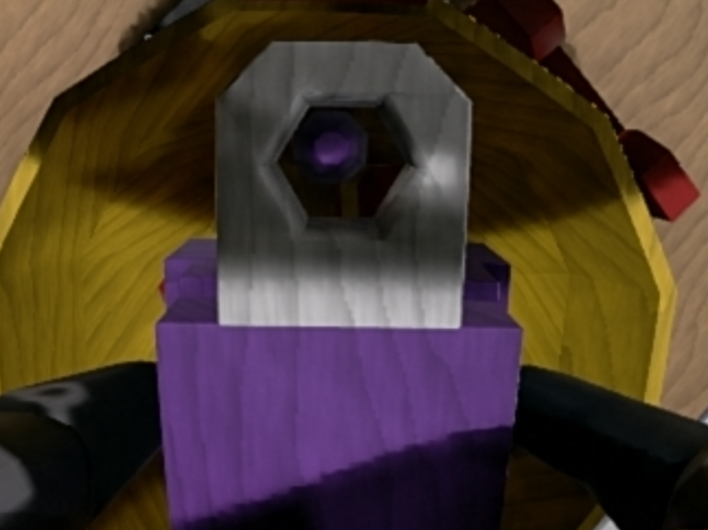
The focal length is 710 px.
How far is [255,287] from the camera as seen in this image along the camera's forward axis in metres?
0.062

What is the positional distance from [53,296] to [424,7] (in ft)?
0.240

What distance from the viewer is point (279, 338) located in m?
0.063

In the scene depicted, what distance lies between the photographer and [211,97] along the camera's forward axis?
11.2 cm

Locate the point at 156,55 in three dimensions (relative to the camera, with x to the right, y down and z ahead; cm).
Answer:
(-2.6, -2.8, 9.0)

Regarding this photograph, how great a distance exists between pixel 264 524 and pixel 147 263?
0.242 ft

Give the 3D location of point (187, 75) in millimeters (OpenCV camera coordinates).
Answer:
(-24, -28, 100)

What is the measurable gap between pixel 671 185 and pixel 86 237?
0.312 ft

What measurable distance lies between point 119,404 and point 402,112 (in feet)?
0.151

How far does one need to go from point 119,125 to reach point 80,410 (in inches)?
1.95

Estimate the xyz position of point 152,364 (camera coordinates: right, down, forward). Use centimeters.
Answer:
(-2.6, 1.3, 8.9)

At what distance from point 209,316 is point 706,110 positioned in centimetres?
13.2

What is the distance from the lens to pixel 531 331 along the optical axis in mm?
128

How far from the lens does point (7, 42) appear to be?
137 millimetres

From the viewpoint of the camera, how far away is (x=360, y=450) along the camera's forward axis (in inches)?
2.58

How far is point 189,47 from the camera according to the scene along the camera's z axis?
3.63 inches

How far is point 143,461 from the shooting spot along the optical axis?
8.2 cm

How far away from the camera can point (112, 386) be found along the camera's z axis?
0.259ft
